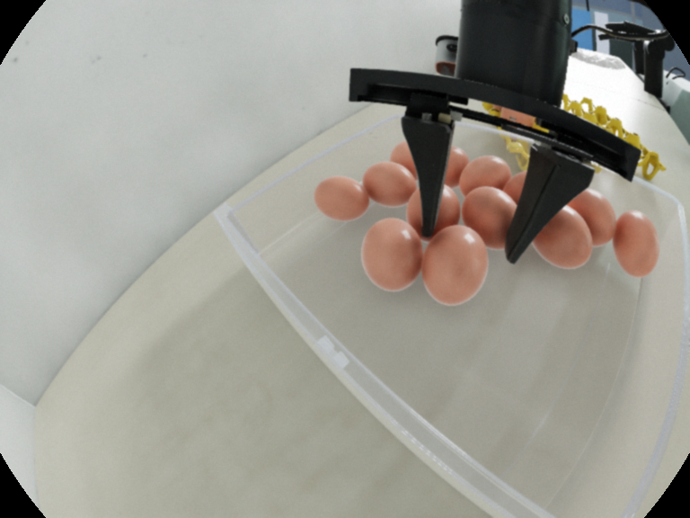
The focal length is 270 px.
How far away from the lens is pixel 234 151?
39.6 cm

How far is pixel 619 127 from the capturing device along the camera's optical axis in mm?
195

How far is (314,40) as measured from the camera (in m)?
0.39

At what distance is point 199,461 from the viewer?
141 millimetres

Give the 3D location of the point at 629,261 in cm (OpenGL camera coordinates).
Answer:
(19.8, -0.2, -11.5)

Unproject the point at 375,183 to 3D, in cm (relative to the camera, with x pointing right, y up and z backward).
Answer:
(2.7, 6.6, -23.3)

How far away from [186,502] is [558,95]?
32.7cm

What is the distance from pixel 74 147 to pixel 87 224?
113 mm

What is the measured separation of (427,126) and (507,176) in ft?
0.45

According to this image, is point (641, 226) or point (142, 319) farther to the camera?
point (142, 319)

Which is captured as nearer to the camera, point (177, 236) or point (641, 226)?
point (641, 226)

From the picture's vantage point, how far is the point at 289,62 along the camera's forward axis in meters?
0.39

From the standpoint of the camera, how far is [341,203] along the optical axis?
0.23m

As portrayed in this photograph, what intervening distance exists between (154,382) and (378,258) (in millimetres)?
243

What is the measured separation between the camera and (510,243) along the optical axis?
140mm

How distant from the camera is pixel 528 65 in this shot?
2.84 inches

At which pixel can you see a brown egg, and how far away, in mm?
(446,253), 145 mm

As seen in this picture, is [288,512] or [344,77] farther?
[344,77]
